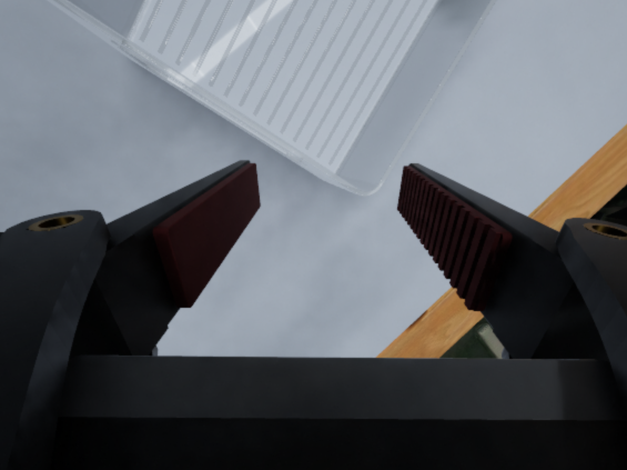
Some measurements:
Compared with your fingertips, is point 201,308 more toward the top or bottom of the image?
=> Bottom
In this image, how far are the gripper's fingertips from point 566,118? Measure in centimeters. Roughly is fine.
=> Approximately 25 cm
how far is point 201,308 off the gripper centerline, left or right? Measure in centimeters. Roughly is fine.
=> Left 10 cm
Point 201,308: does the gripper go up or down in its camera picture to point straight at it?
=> Down
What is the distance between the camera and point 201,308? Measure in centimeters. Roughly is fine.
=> Approximately 19 cm
